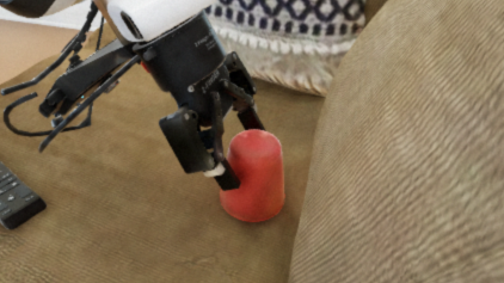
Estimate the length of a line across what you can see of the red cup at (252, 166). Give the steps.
Physical size ≈ 10.4 cm
Opposite edges: (252, 130), (252, 222)
Apparent size = 222 - 130 = 92 px
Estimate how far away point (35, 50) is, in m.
1.84
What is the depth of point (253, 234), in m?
0.41
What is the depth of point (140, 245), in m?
0.40
